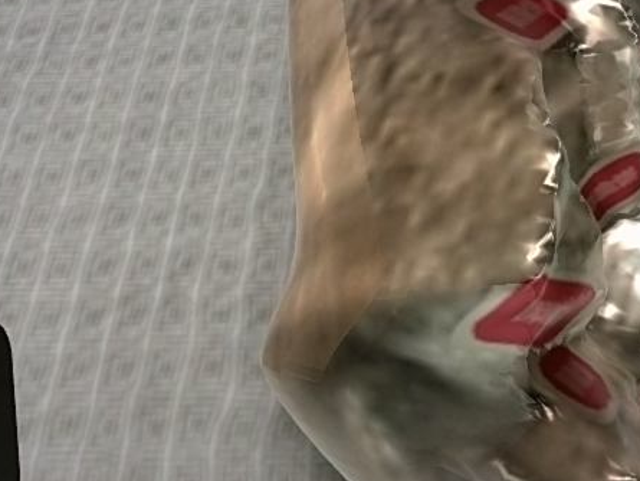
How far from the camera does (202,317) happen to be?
0.686ft

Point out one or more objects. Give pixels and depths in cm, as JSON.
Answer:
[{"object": "shiny gold-brown food package", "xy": [512, 321], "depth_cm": 13.0}]

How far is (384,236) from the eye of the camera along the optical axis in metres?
0.14

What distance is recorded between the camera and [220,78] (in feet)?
0.81

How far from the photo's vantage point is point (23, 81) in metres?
0.26

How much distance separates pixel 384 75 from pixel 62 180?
0.324ft

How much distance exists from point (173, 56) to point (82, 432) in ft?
0.30

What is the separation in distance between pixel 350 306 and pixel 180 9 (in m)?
0.14

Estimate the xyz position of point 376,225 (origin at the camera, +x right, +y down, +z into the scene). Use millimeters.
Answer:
(7, -2, 143)

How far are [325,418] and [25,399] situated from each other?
7.3 centimetres

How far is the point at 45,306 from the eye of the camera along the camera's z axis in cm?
21.6

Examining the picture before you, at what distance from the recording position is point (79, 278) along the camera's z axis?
0.22 m

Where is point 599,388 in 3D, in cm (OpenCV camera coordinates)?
(3.6, 1.9, 14.1)

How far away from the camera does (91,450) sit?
0.641 ft

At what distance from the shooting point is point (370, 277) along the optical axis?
0.459 feet
